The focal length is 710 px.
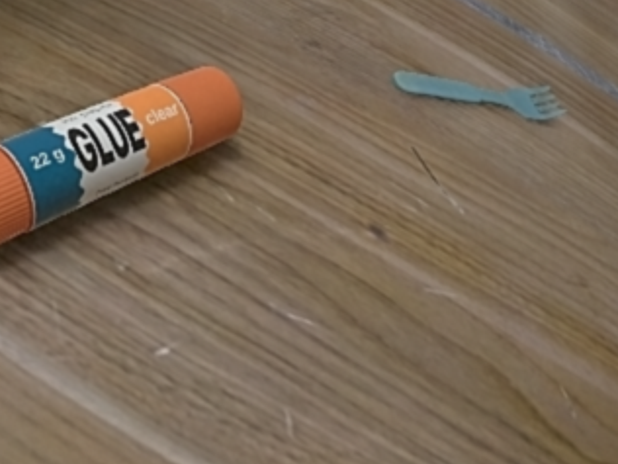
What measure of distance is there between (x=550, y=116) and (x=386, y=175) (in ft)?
0.446

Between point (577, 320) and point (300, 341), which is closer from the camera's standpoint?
point (300, 341)

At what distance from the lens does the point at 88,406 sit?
0.173 meters

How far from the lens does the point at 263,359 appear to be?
205 mm

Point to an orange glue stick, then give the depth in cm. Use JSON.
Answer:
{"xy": [42, 169], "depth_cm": 18.3}

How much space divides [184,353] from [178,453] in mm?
31

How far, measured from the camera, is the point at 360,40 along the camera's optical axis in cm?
34.5

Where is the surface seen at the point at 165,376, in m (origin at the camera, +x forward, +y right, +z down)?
(0.188, -0.039, 0.040)

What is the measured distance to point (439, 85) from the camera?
1.112ft

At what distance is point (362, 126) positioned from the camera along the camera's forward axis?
298 millimetres

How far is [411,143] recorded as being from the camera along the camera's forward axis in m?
0.304

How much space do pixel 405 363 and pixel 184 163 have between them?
10.1 centimetres

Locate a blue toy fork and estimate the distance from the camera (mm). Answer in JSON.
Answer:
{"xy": [511, 100], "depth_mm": 366}

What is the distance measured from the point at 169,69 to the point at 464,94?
0.494 ft

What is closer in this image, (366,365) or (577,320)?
(366,365)

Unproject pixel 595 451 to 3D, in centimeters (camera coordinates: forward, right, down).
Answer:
(23.3, 10.4, 7.8)

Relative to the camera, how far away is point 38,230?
0.658ft

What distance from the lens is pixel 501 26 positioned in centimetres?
43.2
